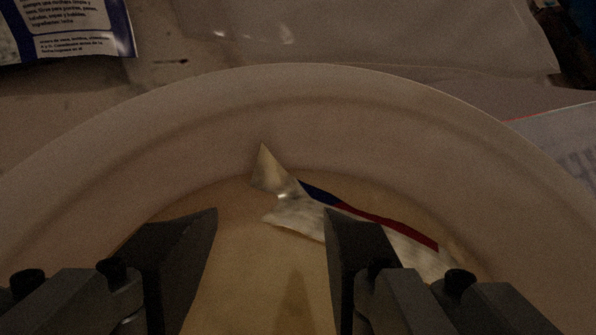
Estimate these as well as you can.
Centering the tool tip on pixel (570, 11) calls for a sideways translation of 268 mm right.
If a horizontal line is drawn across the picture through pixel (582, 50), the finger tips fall below it.
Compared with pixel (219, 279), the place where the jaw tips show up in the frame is higher.
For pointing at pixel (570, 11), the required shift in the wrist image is up.
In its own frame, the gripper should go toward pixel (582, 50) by 270 mm right and 66 mm up.
